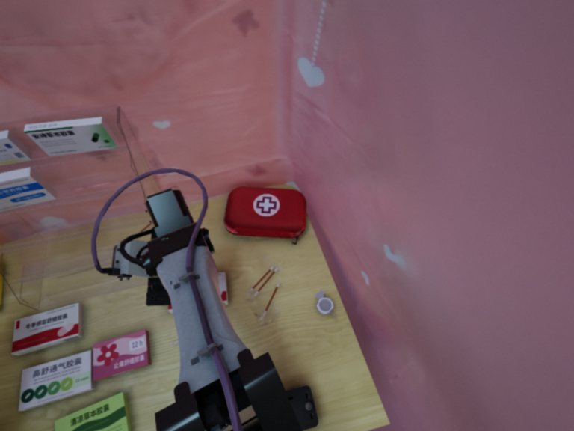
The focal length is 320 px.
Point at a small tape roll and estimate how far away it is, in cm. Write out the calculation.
Pixel: (326, 305)
Endpoints: (320, 289), (326, 314)
Size in the image = √((326 − 320)² + (314 − 289)²) = 26 px
Physical size ≈ 5.4 cm
Distance = focal length × physical size ÷ size in the image = 320 × 5.4 ÷ 26 = 66.5 cm
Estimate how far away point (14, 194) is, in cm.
56.9
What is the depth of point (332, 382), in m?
0.65
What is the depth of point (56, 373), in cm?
63.2
